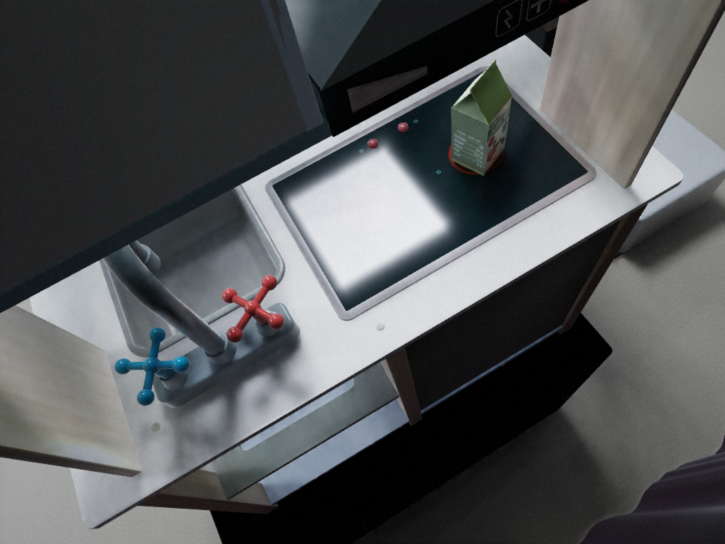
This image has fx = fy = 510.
What's the camera depth reading for the green box at (479, 149)? Answer: 46.1 cm
Estimate the camera's range to the faucet spout at (141, 285). Answer: 31.5 cm
Distance of the red faucet handle at (270, 282) from camera < 20 cm? Answer: no
Does the spot at pixel (97, 229) appear closer to the camera than the blue faucet handle at (147, 394) in this picture? Answer: yes
